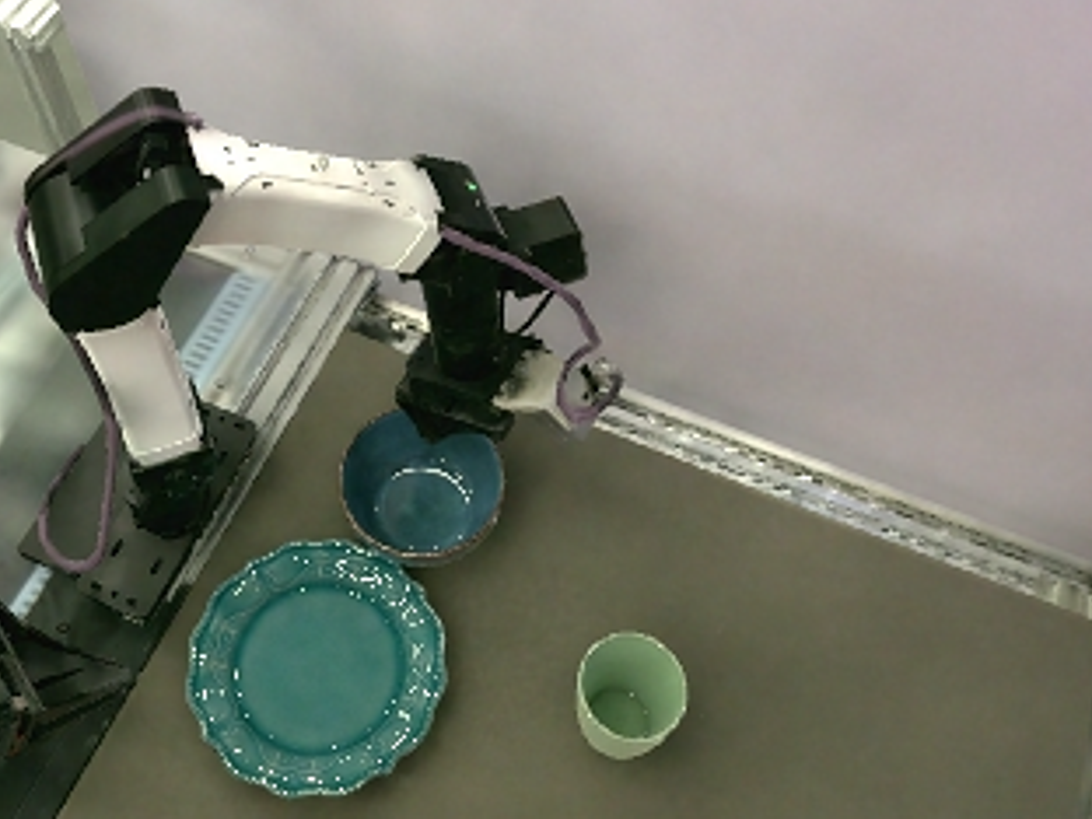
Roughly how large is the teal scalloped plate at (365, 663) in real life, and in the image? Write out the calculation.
True size ≈ 20.6 cm
Opposite edges: (189, 668), (444, 668)
Size in the image = 444 − 189 = 255 px
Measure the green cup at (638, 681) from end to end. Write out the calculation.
True size ≈ 9.0 cm
Opposite edges: (584, 736), (670, 651)
Size in the image = √((670 − 584)² + (736 − 651)²) = 121 px
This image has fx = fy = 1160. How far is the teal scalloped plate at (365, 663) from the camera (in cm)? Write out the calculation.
Distance = focal length × true size ÷ size in the image = 1160 × 20.6 ÷ 255 = 93.7 cm
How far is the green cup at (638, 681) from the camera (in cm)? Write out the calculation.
Distance = focal length × true size ÷ size in the image = 1160 × 9.0 ÷ 121 = 86.3 cm
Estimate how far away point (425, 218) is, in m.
0.76
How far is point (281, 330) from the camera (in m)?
1.14
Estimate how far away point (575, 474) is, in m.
1.05
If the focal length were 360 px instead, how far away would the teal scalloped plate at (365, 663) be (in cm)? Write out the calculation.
Distance = focal length × true size ÷ size in the image = 360 × 20.6 ÷ 255 = 29.1 cm
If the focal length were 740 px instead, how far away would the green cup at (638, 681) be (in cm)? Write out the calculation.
Distance = focal length × true size ÷ size in the image = 740 × 9.0 ÷ 121 = 55.0 cm
